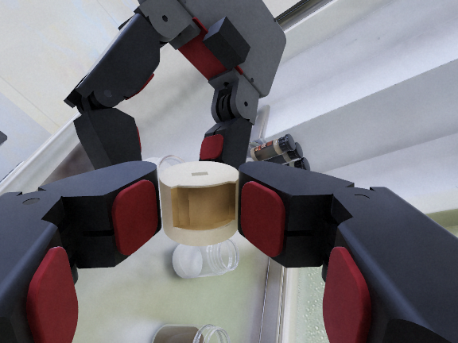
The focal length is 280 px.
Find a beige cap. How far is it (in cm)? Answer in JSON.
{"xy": [183, 186], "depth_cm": 14.8}
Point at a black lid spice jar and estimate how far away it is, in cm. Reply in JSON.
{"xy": [265, 154], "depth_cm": 66.7}
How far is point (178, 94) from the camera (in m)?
0.564
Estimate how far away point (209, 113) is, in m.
0.633
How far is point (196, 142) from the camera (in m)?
0.562
